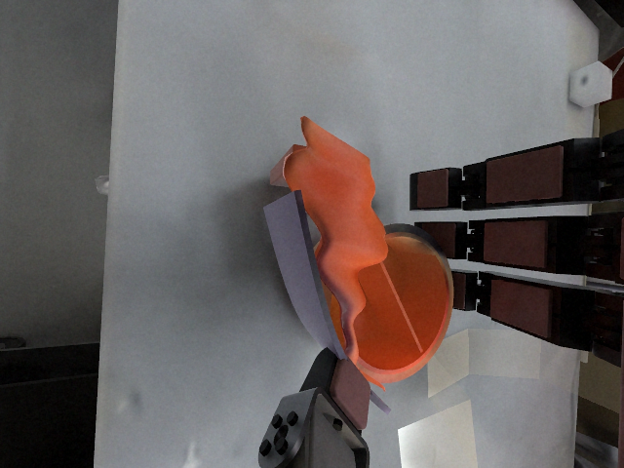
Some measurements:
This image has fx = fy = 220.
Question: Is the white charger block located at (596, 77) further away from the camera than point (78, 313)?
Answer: no

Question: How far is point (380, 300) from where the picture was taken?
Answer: Maybe 0.147 m.

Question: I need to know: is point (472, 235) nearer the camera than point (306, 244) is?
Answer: no

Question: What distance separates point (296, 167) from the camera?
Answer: That's 0.089 m.

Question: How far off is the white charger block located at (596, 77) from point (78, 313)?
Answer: Best guess: 1.299 m.

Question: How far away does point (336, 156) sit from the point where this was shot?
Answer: Its depth is about 0.096 m.

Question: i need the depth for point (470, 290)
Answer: Point (470, 290) sits about 0.152 m away.

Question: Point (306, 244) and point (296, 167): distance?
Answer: Best guess: 0.031 m.

